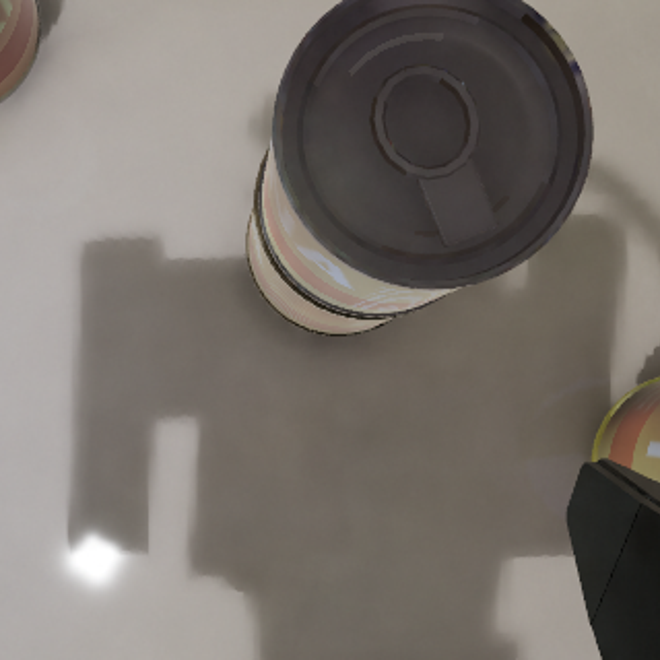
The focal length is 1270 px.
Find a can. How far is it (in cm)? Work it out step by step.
Location: (397, 178)
Edge pixels: (266, 158), (591, 158)
Apparent span = 591 − 266 = 325 px
Physical span ≈ 5.4 cm
Depth = focal length × physical span / apparent span = 1270 × 5.4 / 325 = 21.1 cm
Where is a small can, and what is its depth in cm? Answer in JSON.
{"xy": [275, 291], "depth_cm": 33.3}
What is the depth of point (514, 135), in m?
0.217
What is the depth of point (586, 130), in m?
0.213
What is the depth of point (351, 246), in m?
0.216
